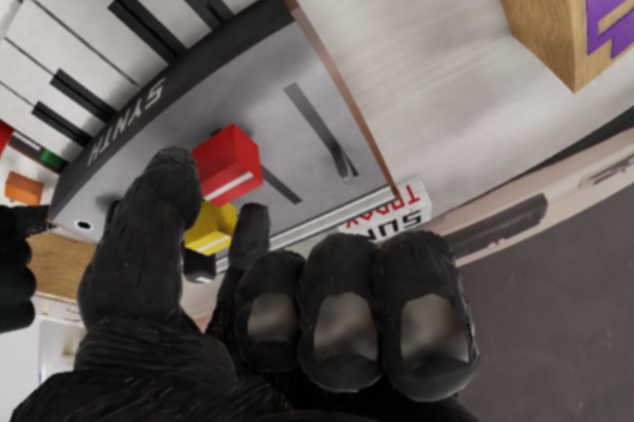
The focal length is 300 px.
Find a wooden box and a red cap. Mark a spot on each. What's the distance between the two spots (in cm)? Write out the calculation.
Wooden box: pixel (556, 29), depth ≈ 10.9 cm
Red cap: pixel (224, 157), depth ≈ 10.8 cm
Offset in the image plane ≈ 20.1 cm
Depth offset = 10.9 - 10.8 = 0.1 cm
Straight-line distance = √(offset in the image plane² + depth offset²) = √(20.1² + 0.1²) = 20.1 cm
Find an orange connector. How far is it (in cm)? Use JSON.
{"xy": [32, 192], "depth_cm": 20.1}
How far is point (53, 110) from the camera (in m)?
0.114
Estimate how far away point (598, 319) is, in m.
0.266
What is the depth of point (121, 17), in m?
0.091
